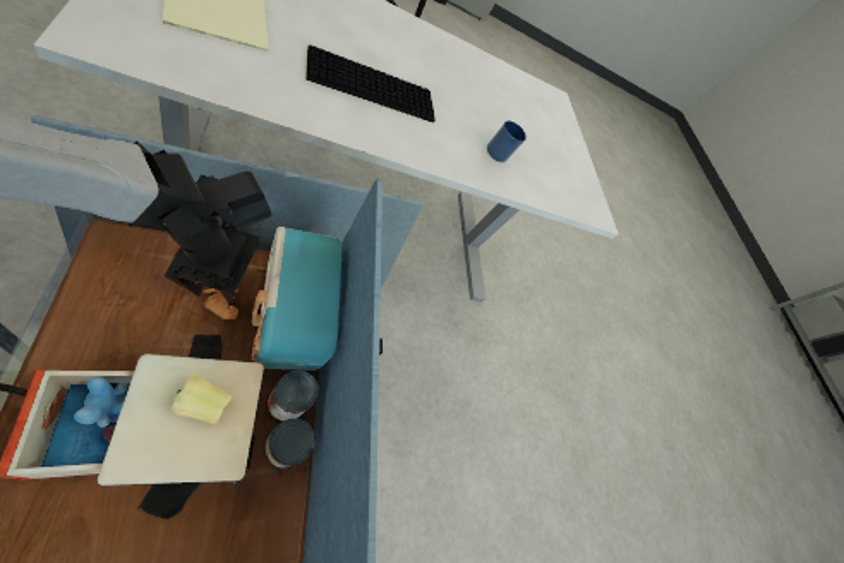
Q: What's the span of the teal toy at pixel 306,294 along its longest direction? (Unit: cm) Tell me briefly.
A: About 22.2 centimeters, I think.
Q: width of the teal toy at pixel 306,294? (Unit: cm) Tell me briefly.
A: 12.1 centimeters or so.
Q: Does the computer keyboard or the yellow toy bell pepper sit farther from the camera? Answer in a sentence.
A: My answer is the computer keyboard.
